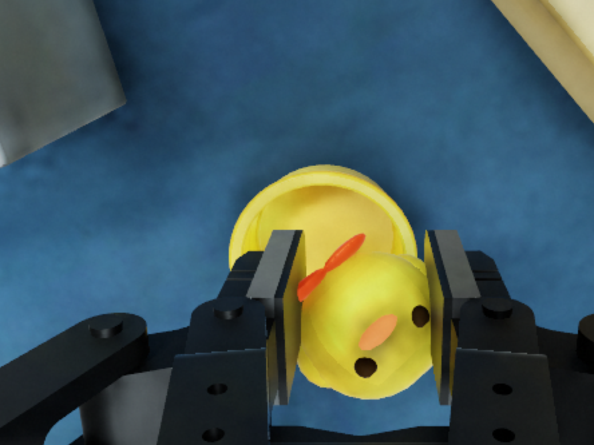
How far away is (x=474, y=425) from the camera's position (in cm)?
7.8

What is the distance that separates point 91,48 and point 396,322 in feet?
0.318

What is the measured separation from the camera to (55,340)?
0.112 m

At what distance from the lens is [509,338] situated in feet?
0.345

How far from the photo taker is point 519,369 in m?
0.088

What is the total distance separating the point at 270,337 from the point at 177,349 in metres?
0.016

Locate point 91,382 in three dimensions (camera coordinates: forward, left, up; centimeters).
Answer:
(10.5, 2.9, -2.3)

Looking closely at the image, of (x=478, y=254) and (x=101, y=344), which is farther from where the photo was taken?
(x=478, y=254)

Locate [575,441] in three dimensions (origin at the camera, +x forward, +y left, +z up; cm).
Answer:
(10.9, -4.4, -3.5)

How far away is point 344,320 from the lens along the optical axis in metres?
0.142

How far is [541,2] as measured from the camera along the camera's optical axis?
10.5cm

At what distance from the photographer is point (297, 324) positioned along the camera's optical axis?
14.7cm

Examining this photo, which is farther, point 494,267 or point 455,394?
point 494,267

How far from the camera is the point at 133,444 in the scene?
115 millimetres

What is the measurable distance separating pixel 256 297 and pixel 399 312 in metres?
0.033

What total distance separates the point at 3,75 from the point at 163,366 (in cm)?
6.2

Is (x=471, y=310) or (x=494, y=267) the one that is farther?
(x=494, y=267)
